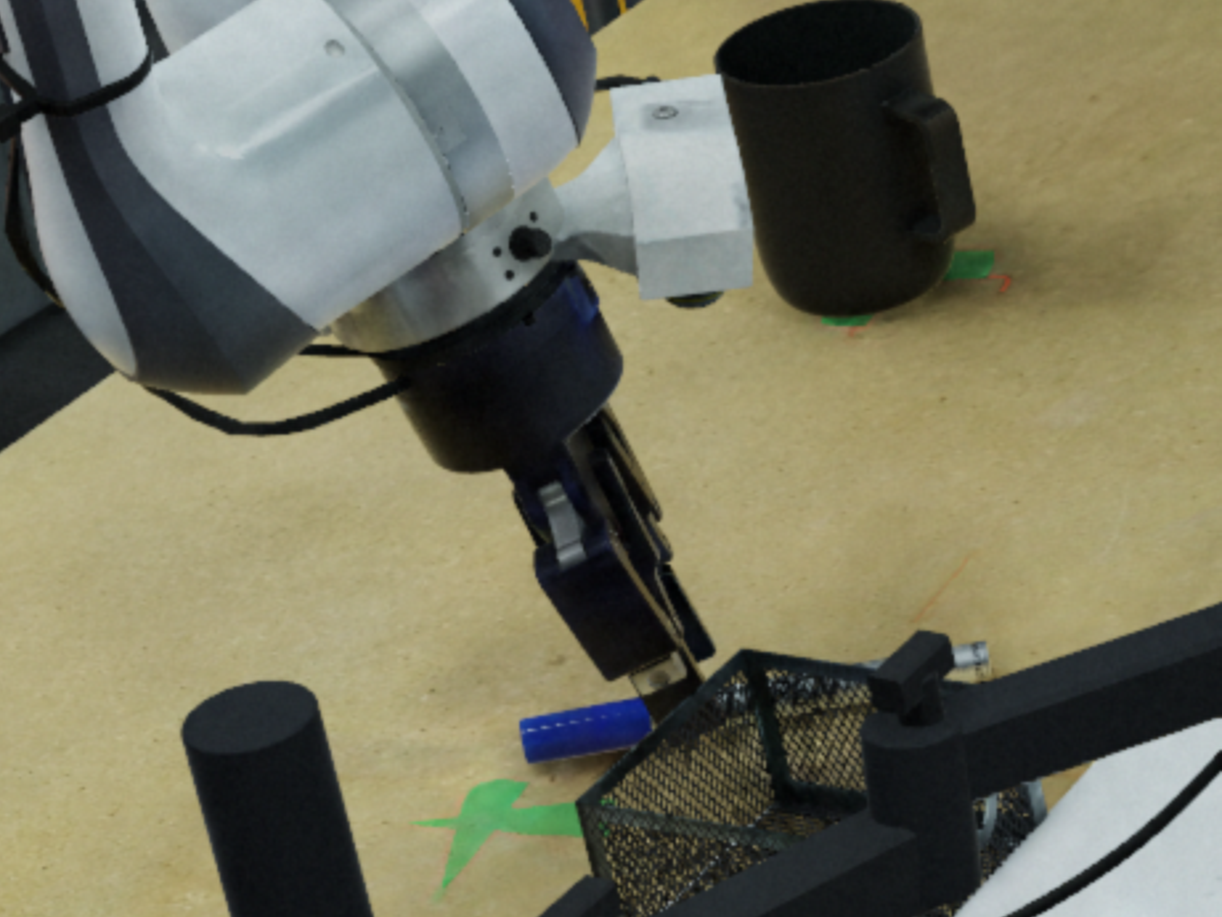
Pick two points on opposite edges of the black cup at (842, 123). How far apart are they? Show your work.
Actual size ≈ 12.9 cm
Edge pixels: (815, 0), (885, 310)
Size in the image = √((885 − 815)² + (310 − 0)²) = 318 px
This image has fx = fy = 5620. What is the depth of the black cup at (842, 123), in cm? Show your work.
Distance = focal length × actual size ÷ size in the image = 5620 × 12.9 ÷ 318 = 228.0 cm
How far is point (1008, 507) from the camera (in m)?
2.039
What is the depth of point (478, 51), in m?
1.707
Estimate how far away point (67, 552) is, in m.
2.176
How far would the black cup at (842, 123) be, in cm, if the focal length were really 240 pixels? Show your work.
Distance = focal length × actual size ÷ size in the image = 240 × 12.9 ÷ 318 = 9.7 cm
